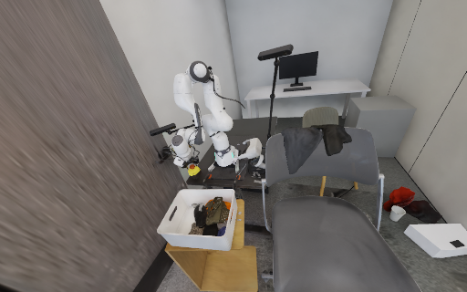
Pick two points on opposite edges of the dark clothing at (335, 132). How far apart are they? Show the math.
Physical size: about 10.7 cm
Opposite edges: (323, 140), (344, 128)
Size in the image = sqrt((344 - 323)^2 + (140 - 128)^2) = 24 px
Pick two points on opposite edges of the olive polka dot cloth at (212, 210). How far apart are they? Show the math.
Physical size: about 15.2 cm
Opposite edges: (212, 223), (214, 197)
Size in the image = sqrt((214 - 212)^2 + (223 - 197)^2) = 26 px
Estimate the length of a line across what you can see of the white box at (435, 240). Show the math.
Physical size: about 24.4 cm
Opposite edges: (435, 223), (435, 257)
Size in the image = 257 - 223 = 34 px
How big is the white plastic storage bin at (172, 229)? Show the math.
Physical size: about 40.4 cm
Opposite edges: (166, 214), (235, 220)
Size in the image = sqrt((235 - 166)^2 + (220 - 214)^2) = 69 px
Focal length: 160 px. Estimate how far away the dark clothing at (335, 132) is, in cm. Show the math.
Depth = focal length * physical size / size in the image = 160 * 10.7 / 24 = 71.3 cm
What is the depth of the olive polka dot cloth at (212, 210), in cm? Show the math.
Depth = focal length * physical size / size in the image = 160 * 15.2 / 26 = 93.5 cm
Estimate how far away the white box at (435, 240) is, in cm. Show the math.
Depth = focal length * physical size / size in the image = 160 * 24.4 / 34 = 114.8 cm
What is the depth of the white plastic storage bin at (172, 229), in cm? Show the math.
Depth = focal length * physical size / size in the image = 160 * 40.4 / 69 = 93.7 cm
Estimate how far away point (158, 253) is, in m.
1.281
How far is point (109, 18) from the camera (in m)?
1.032
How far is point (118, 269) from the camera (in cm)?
99.9
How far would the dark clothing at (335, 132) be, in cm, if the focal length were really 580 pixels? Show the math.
Depth = focal length * physical size / size in the image = 580 * 10.7 / 24 = 258.6 cm
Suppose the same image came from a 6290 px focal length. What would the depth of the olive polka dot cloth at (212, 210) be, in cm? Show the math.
Depth = focal length * physical size / size in the image = 6290 * 15.2 / 26 = 3677.2 cm
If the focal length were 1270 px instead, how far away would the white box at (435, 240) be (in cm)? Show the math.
Depth = focal length * physical size / size in the image = 1270 * 24.4 / 34 = 911.4 cm
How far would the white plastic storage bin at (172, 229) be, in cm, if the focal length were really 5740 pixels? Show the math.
Depth = focal length * physical size / size in the image = 5740 * 40.4 / 69 = 3360.8 cm
